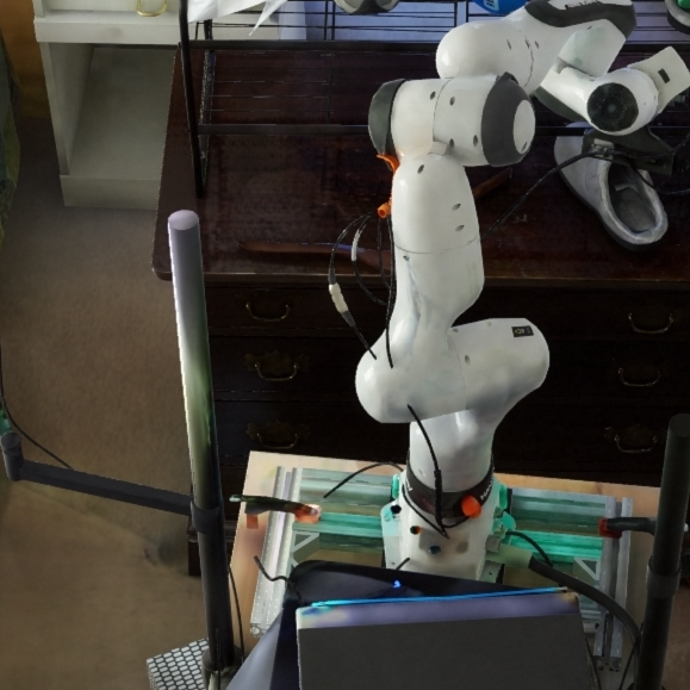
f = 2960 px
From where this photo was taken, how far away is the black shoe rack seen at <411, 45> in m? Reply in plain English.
Roughly 4.27 m from the viewpoint.
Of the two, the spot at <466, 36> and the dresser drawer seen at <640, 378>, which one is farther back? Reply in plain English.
My answer is the dresser drawer seen at <640, 378>.
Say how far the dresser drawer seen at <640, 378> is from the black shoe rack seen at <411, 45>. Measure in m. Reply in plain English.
My estimate is 0.69 m.
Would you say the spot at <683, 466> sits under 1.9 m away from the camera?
No
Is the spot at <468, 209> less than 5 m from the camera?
Yes
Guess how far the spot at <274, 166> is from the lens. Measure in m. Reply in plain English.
Estimated at 4.56 m.
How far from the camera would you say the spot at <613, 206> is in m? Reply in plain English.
4.45 m.
